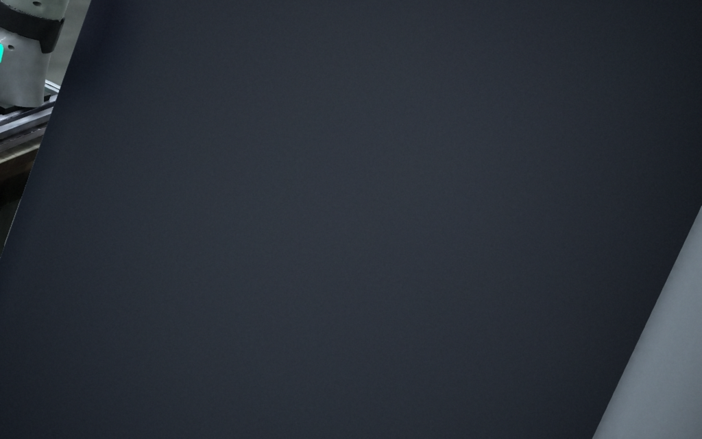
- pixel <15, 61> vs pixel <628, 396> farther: pixel <15, 61>
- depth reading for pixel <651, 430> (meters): 1.0
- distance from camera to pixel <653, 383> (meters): 1.2
